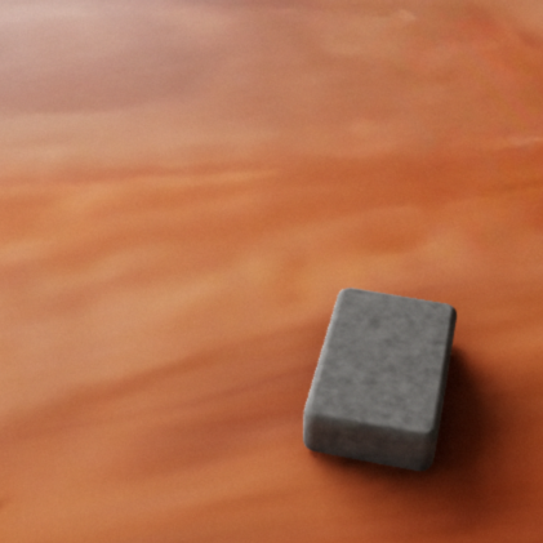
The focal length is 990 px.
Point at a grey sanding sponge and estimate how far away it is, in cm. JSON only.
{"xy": [390, 335], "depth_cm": 22.0}
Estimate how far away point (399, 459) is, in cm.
20.5
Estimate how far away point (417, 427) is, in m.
0.20
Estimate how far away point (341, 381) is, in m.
0.21
